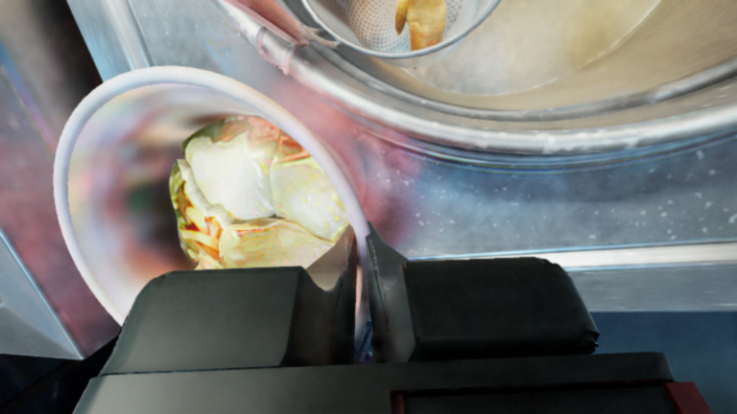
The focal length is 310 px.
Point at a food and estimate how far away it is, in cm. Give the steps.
Position in the image: (230, 144)
Opposite edges: (226, 211), (233, 116)
Span in pixels = sqrt((233 - 226)^2 + (211 - 116)^2) = 95 px
True span: about 5.2 cm
Distance = focal length * true span / span in pixels = 310 * 5.2 / 95 = 17.0 cm
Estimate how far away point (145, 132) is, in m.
0.158
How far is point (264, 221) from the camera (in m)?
0.174
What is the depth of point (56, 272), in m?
0.199
